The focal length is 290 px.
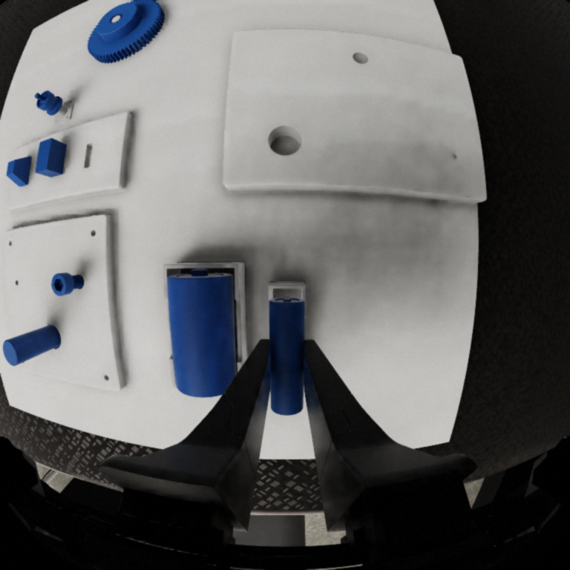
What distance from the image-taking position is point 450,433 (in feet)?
0.543

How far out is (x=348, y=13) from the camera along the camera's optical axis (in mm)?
134

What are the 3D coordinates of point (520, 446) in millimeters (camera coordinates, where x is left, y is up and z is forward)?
(-224, -154, 178)

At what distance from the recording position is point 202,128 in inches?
5.69

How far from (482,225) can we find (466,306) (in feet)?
0.180

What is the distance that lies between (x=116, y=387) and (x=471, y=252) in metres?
0.238

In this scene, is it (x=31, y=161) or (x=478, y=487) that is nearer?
(x=31, y=161)

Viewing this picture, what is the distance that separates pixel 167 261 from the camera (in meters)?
0.153

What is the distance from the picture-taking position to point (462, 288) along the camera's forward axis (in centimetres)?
15.4

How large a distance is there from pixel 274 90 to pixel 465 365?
7.99 inches

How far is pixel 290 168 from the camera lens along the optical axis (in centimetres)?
13.4

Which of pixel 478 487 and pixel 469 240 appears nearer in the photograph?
pixel 469 240

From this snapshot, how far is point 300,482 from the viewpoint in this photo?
178mm

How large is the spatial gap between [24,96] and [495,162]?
383 millimetres

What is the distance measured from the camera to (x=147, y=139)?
0.145 metres

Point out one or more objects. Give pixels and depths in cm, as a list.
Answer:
- blue peg (34, 347): 12.5 cm
- small blue fastener (68, 283): 12.9 cm
- large blue cylinder (197, 369): 12.5 cm
- narrow blue cylinder (286, 366): 11.2 cm

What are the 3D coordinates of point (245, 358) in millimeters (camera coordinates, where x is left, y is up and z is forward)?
(21, -40, 151)

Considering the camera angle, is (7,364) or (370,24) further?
(7,364)
